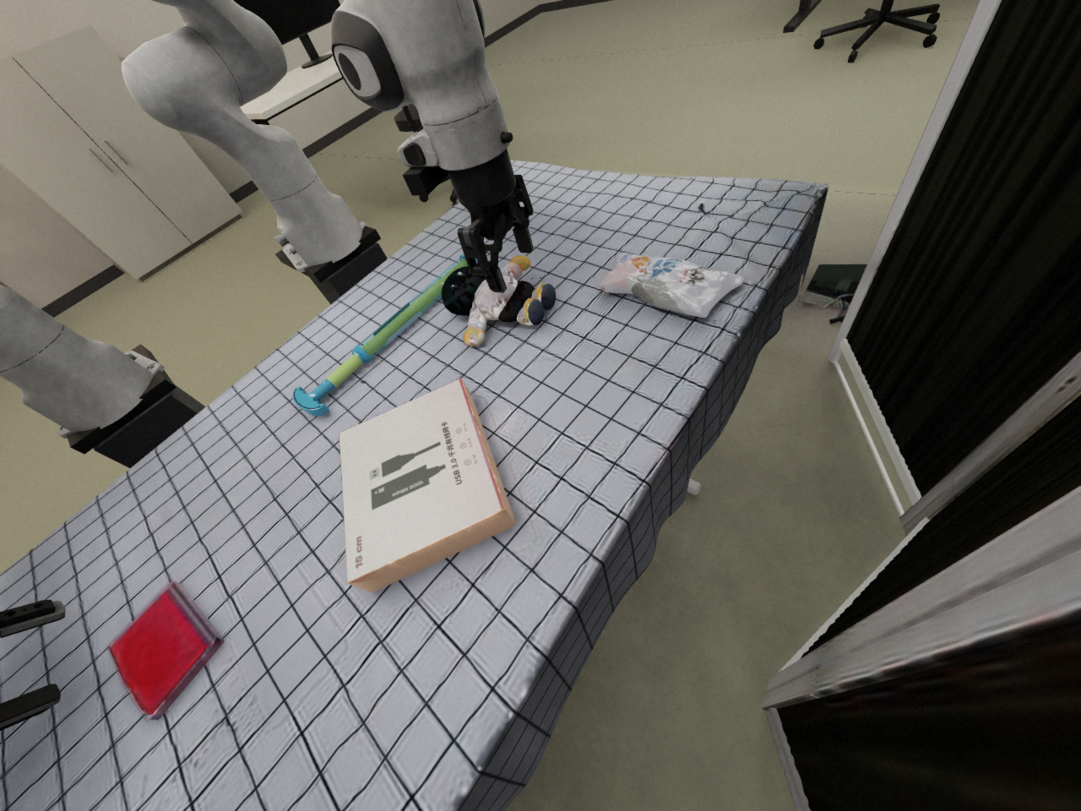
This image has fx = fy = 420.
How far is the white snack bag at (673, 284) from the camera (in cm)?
61.1
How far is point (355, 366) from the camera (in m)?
0.671
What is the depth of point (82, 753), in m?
0.418
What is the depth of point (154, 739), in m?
0.410
